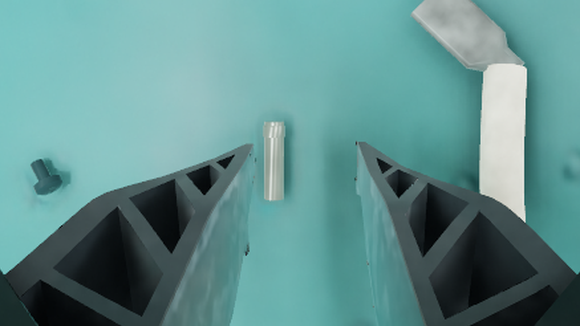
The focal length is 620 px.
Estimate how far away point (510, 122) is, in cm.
13.2
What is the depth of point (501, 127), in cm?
13.2
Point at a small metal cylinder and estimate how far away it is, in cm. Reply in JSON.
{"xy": [272, 186], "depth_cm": 14.7}
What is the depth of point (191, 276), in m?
0.070
